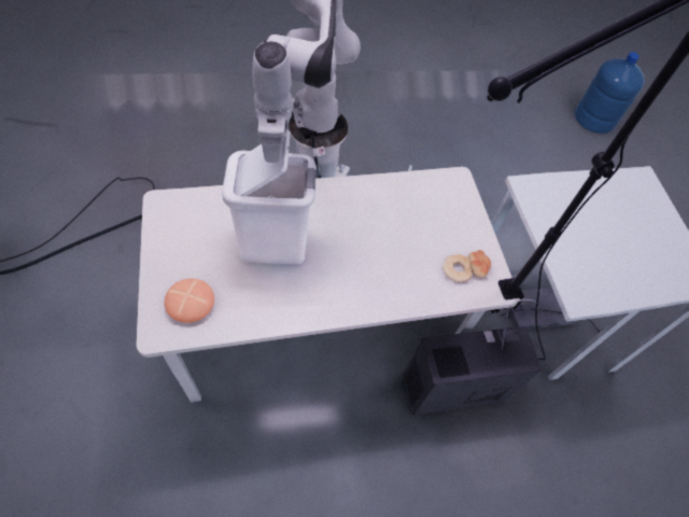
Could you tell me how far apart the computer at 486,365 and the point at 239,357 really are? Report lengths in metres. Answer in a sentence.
The computer at 486,365 and the point at 239,357 are 1.07 meters apart.
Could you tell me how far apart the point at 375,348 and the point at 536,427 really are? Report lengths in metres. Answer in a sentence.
The point at 375,348 and the point at 536,427 are 0.78 meters apart.
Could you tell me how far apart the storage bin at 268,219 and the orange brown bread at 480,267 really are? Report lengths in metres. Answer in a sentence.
The storage bin at 268,219 and the orange brown bread at 480,267 are 0.73 meters apart.
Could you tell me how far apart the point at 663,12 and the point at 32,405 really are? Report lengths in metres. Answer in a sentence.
The point at 663,12 and the point at 32,405 are 2.42 meters apart.
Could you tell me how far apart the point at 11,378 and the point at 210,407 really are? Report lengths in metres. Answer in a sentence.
The point at 11,378 and the point at 210,407 are 0.85 meters apart.
